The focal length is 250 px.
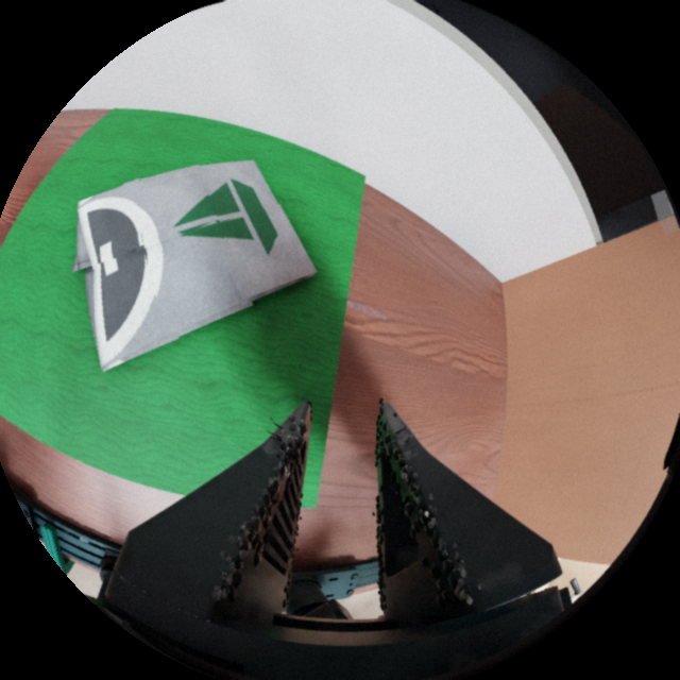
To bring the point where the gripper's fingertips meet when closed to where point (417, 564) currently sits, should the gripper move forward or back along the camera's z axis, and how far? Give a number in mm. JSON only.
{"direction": "back", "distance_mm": 60}

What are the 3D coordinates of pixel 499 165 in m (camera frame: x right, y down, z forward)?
(0.315, -0.345, 0.333)

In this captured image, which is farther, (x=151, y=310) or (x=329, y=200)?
(x=329, y=200)

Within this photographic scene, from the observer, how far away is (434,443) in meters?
0.421

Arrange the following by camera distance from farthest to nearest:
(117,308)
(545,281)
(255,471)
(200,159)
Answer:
(545,281)
(200,159)
(117,308)
(255,471)

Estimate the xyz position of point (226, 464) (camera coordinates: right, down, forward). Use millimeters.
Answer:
(-94, 104, 175)

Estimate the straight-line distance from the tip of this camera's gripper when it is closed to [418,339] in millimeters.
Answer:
381

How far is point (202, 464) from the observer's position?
16.6 centimetres

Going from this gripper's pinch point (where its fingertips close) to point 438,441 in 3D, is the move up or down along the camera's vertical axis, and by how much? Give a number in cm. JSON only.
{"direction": "down", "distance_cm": 16.7}

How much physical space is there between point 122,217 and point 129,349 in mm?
118

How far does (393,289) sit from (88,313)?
0.446 meters

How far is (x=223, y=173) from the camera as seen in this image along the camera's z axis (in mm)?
197

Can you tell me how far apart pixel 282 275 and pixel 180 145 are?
238 millimetres

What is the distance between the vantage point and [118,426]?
0.137 meters

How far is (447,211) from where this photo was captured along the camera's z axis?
499mm

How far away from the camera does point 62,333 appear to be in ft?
0.394

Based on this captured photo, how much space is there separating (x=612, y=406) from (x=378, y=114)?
765mm

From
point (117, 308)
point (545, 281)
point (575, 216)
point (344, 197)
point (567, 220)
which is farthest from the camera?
point (545, 281)

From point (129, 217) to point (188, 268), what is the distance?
8.3 centimetres

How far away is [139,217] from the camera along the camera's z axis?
14.8 centimetres

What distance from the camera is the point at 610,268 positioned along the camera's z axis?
0.344 meters

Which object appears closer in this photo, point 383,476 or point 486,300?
point 383,476

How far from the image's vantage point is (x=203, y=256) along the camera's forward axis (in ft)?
0.584

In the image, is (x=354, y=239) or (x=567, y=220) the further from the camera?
(x=567, y=220)

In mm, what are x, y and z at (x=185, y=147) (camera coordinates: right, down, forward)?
(-191, -238, 199)

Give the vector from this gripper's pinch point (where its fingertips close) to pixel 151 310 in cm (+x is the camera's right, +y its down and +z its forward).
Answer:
(-14.9, -5.2, 6.0)

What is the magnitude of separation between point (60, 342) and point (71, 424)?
0.236 feet
